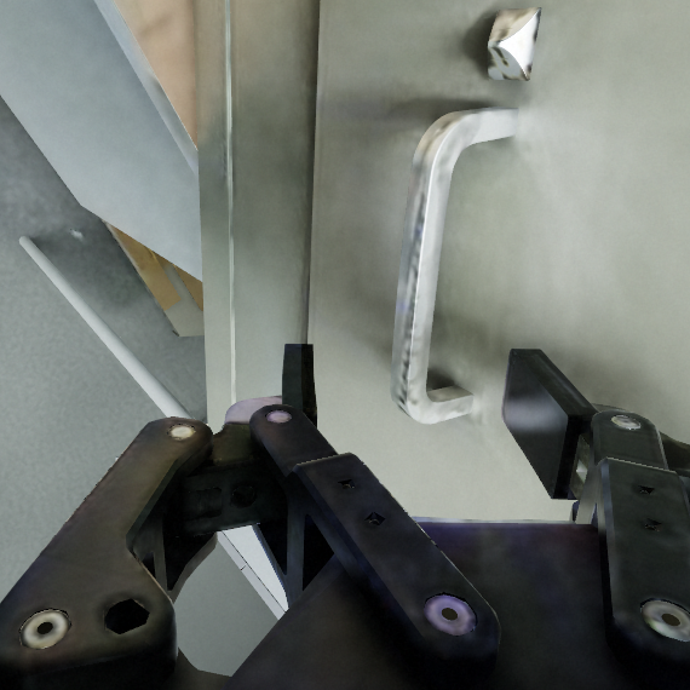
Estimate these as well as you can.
Point x=269, y=79 lies at roughly 28.2 cm from the camera.
To touch point x=245, y=67, the robot must shift its gripper 5.5 cm left, 8.1 cm up and 16.8 cm forward.
Measured from the fingertips in the gripper frame, point x=482, y=239 lies 2.5 cm right, 3.2 cm up and 2.8 cm forward.
In the left-right direction, point x=269, y=79 is displaced from the claw by 4.3 cm left.
